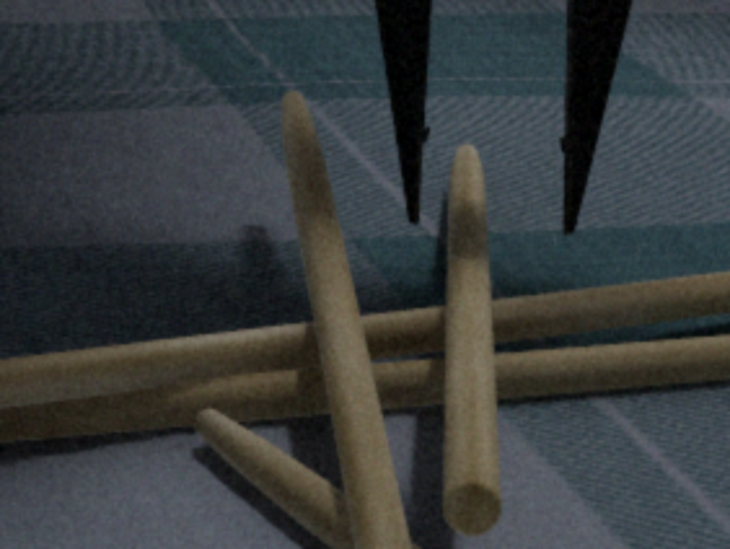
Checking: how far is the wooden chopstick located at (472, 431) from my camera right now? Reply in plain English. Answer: I'd say 0.30 meters.
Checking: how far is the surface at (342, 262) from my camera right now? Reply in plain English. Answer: I'd say 0.38 meters.
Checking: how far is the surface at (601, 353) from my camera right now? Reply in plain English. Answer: I'd say 0.38 meters.
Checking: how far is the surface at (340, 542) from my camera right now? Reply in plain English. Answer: I'd say 0.32 meters.
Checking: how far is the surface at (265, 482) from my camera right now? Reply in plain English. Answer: I'd say 0.34 meters.
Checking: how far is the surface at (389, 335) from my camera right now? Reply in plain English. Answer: I'd say 0.37 meters.
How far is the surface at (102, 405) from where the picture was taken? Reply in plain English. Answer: About 0.36 meters.
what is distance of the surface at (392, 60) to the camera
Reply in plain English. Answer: Approximately 0.40 meters.
